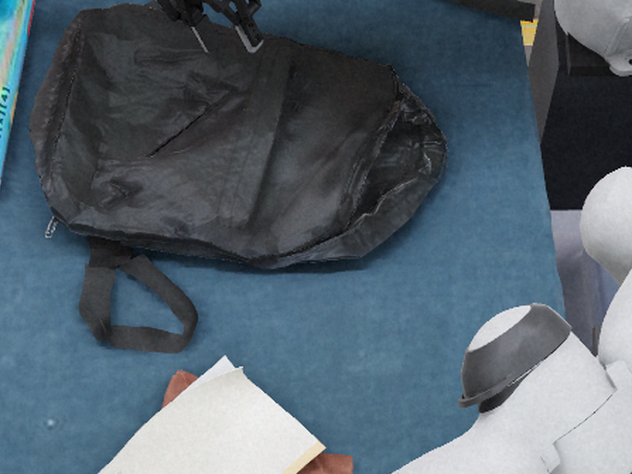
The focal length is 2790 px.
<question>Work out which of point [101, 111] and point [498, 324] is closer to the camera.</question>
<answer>point [498, 324]</answer>
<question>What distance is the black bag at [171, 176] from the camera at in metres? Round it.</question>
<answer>3.1</answer>
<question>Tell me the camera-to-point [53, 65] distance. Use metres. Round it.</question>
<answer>3.2</answer>
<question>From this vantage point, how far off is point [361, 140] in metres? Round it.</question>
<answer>3.1</answer>
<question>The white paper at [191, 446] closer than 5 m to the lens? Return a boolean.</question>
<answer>true</answer>
